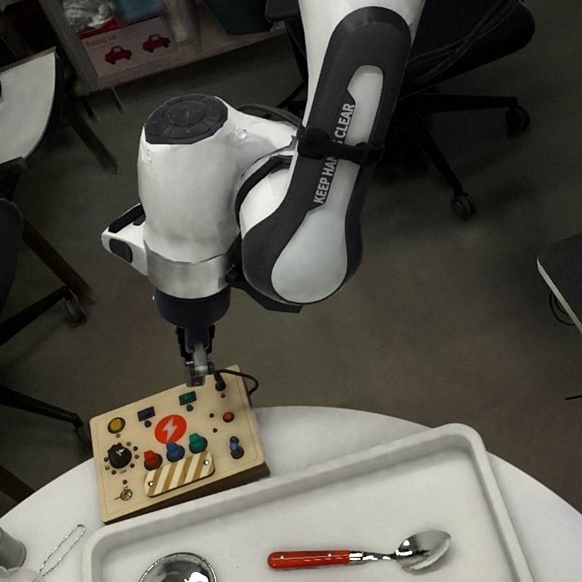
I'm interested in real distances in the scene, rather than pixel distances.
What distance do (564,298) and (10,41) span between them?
1899 mm

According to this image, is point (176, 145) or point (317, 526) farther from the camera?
point (317, 526)

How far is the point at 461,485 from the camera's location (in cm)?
94.8

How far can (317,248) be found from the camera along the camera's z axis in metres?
0.715

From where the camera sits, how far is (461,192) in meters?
2.190

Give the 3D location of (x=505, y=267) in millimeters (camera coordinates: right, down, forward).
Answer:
(496, -55, 2089)

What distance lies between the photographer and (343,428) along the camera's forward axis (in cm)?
103.6

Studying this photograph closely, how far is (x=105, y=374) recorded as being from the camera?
2191 mm

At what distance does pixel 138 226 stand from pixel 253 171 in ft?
0.497

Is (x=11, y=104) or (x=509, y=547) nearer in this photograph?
(x=509, y=547)

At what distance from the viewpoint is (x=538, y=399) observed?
6.039 feet

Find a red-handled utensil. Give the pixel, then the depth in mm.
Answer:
(425, 543), 908 mm

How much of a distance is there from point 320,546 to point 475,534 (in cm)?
15.9

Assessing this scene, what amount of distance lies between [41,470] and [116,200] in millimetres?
885

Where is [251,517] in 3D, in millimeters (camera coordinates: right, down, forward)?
(-43, 247, 986)

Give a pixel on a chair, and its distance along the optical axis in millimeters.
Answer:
[23,132], 2230 millimeters

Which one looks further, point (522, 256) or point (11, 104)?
point (11, 104)

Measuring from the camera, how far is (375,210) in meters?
2.323

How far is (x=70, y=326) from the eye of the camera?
91.79 inches
